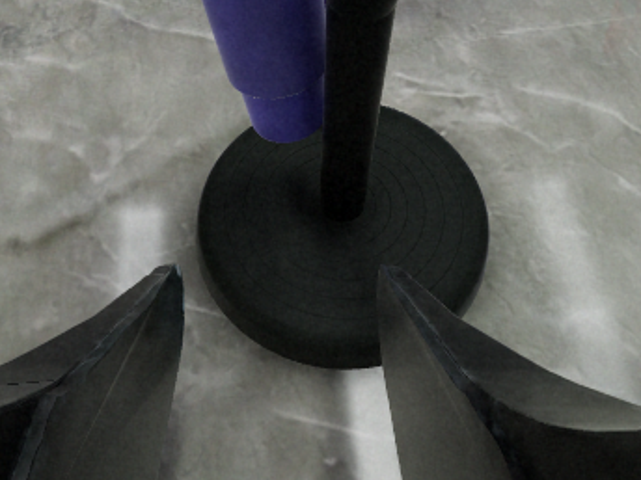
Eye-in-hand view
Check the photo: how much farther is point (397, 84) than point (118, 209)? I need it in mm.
Approx. 36 mm.
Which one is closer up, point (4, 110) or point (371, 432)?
Point (371, 432).
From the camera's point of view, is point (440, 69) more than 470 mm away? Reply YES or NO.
NO.
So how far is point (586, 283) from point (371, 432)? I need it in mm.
Approx. 101 mm.
